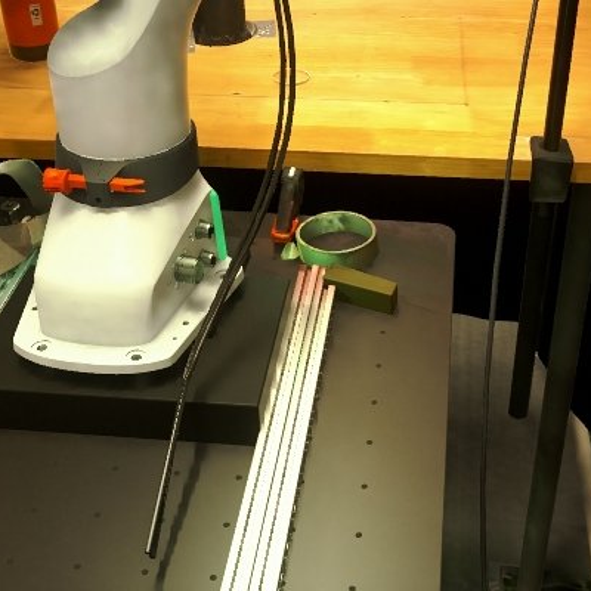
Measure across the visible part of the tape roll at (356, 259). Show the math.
Physical span ≈ 8.2 cm
Edges: (297, 240), (377, 240)
Apparent span = 377 − 297 = 80 px
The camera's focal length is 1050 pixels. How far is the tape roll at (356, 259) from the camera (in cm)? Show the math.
Depth = focal length × physical span / apparent span = 1050 × 8.2 / 80 = 107.6 cm
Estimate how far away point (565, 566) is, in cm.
182.2
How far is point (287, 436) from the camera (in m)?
0.847
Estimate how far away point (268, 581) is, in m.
0.738
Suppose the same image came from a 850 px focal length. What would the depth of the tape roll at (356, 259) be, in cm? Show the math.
Depth = focal length × physical span / apparent span = 850 × 8.2 / 80 = 87.1 cm
